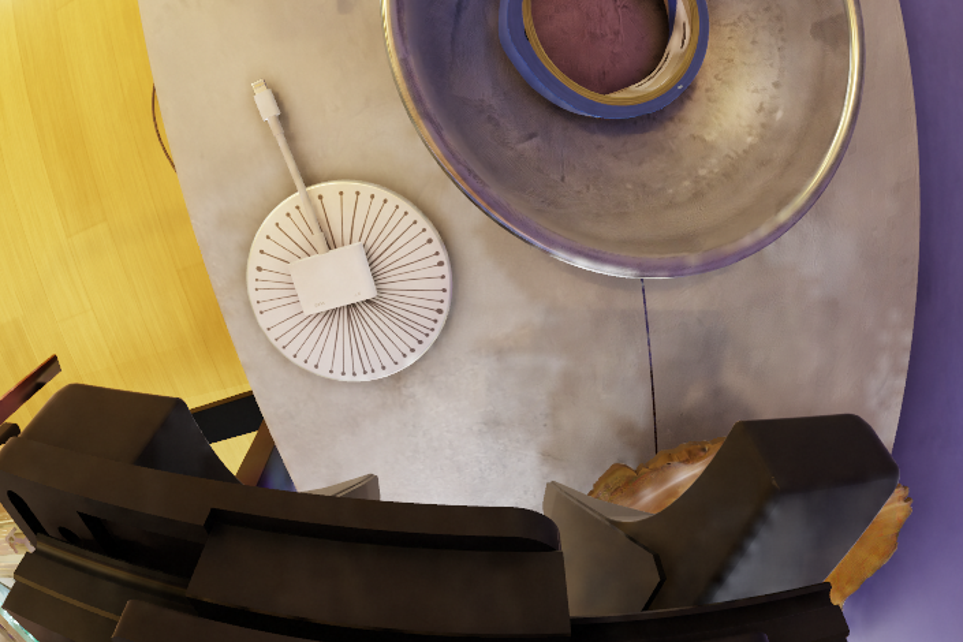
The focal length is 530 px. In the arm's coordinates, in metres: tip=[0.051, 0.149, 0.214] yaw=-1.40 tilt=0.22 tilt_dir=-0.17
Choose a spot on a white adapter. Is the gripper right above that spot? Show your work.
White adapter: pixel (343, 277)
Going straight down, the gripper lands at: (451, 338)
Gap right in the picture ≈ -0.051 m
Gap up in the picture ≈ 0.037 m
Picture right, in the arm's axes = (cos(yaw), sin(yaw)) = (cos(-1.40), sin(-1.40)) = (0.170, -0.985)
Picture up, in the arm's axes = (-sin(yaw), cos(yaw)) = (0.985, 0.170)
Move = gap right × picture right + gap up × picture up = -0.051 × (0.170, -0.985) + 0.037 × (0.985, 0.170) = (0.028, 0.057) m
Goal = tip + move = (0.051, 0.149) + (0.028, 0.057) = (0.079, 0.206) m
Length of the move = √(0.028² + 0.057²) = 0.064 m
Lined up (within 0.02 m)? 0.064 ≥ 0.02, so no
